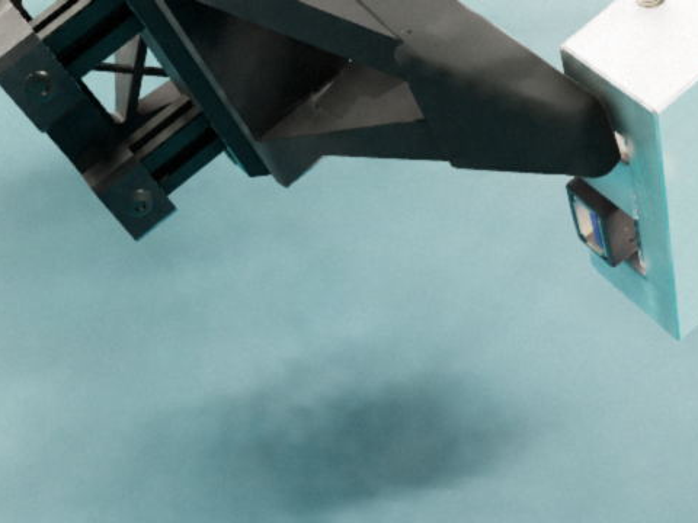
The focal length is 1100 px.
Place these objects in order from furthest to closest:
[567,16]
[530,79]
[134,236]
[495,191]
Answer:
[567,16] → [495,191] → [134,236] → [530,79]

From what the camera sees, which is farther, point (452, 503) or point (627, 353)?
point (627, 353)

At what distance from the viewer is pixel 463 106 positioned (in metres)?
0.153

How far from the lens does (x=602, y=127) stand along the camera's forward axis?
14.4cm

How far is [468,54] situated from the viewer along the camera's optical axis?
14.9 centimetres

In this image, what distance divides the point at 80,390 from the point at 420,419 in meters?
0.075

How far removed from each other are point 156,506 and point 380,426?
0.156 feet

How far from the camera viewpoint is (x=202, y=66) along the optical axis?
0.192 meters

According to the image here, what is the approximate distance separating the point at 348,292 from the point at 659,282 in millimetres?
99

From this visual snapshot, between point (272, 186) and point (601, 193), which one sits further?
point (272, 186)

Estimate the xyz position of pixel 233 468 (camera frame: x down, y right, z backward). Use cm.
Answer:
(4.1, -2.3, -21.8)

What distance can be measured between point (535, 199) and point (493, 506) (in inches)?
4.08

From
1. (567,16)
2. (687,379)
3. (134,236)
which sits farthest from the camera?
(567,16)

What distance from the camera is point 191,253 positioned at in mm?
278

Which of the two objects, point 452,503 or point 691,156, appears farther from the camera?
point 452,503

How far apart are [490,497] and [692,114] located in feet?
0.310

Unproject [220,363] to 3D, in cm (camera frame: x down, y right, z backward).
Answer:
(2.3, -2.9, -24.4)

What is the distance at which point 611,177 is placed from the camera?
160mm

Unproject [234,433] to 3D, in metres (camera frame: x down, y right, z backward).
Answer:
(0.035, -0.023, -0.226)

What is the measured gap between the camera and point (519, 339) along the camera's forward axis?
24.3cm

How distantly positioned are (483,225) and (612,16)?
138mm

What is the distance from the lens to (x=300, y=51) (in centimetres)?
20.0

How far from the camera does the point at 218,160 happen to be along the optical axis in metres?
0.314
